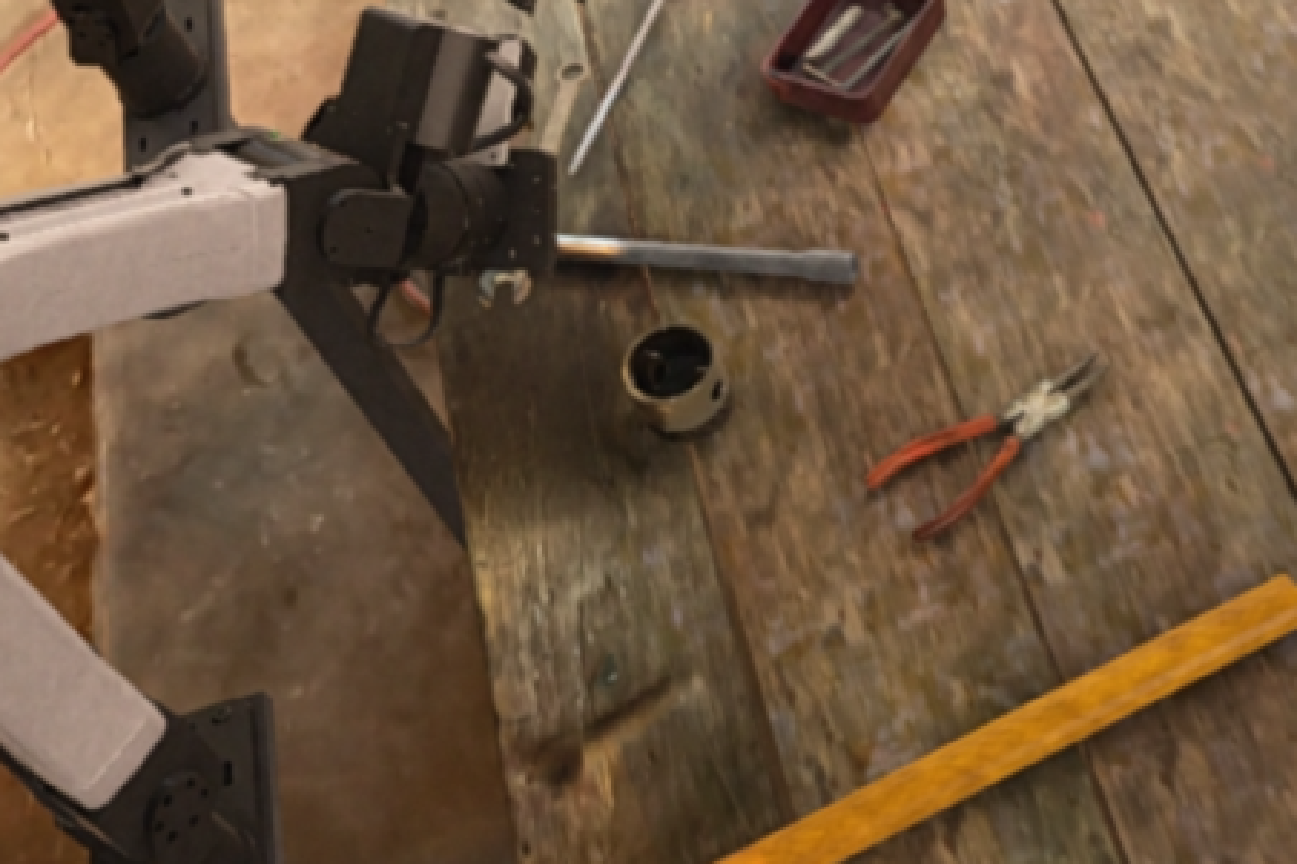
(1) Judging by the image, how wide do you think the metal piston is?
A) 5.4cm
B) 2.7cm
Solution: A
(2) Which of the two, the metal piston or the long yellow bar at (1114,696), is further from the camera?
A) the long yellow bar
B) the metal piston
Solution: B
